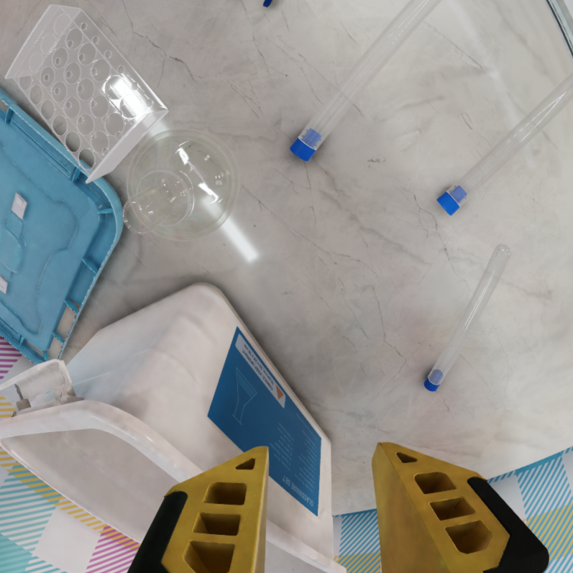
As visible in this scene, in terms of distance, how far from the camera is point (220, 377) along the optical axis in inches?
9.66

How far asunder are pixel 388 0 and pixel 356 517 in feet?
2.48

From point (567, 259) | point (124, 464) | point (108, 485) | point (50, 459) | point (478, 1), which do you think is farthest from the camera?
point (124, 464)

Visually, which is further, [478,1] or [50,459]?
[50,459]

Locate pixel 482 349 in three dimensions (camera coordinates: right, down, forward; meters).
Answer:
(0.192, 0.059, 0.296)

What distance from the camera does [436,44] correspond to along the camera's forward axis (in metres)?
0.17

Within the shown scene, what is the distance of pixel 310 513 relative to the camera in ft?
0.91

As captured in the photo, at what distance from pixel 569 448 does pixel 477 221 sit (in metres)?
0.50

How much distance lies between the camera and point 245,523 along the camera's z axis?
6.7 cm

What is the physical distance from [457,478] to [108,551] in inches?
22.35

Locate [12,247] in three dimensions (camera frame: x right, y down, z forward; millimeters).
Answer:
(-308, -49, 302)

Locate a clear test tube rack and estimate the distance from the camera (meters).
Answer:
[46,38], 0.176 meters

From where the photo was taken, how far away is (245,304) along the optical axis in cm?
30.7

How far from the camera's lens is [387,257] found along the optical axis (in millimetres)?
263

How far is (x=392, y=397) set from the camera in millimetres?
346

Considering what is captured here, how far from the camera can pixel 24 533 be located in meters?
0.29

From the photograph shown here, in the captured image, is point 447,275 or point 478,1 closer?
point 478,1

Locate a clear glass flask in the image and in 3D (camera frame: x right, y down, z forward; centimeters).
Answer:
(164, 194), at (-6.8, -5.2, 18.0)
